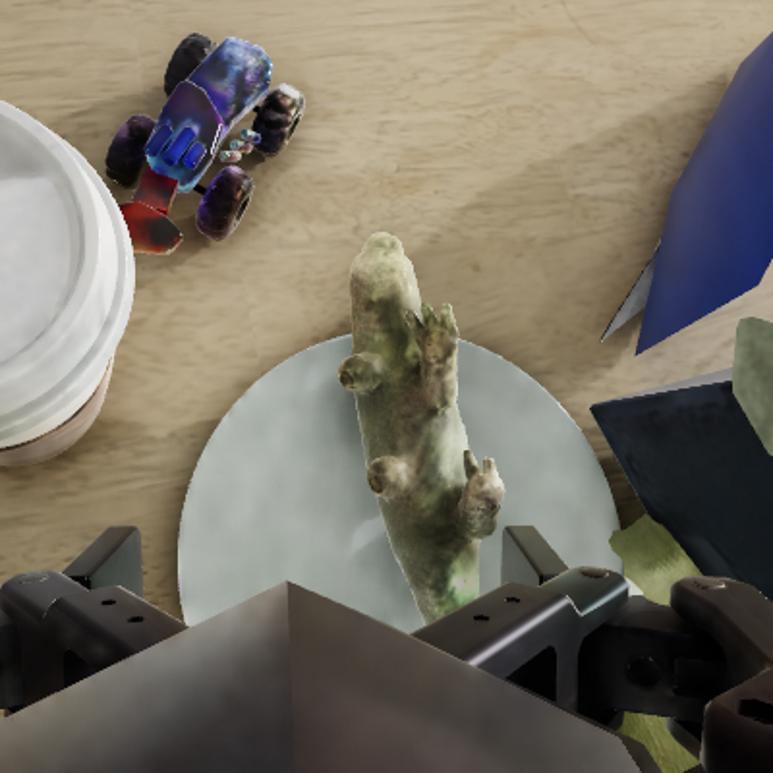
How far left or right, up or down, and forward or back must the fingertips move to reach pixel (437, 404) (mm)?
right by 37, then up by 32, then forward by 70
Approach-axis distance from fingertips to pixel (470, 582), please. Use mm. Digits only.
57
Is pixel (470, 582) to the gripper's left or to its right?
right
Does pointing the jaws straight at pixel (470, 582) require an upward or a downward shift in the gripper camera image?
down
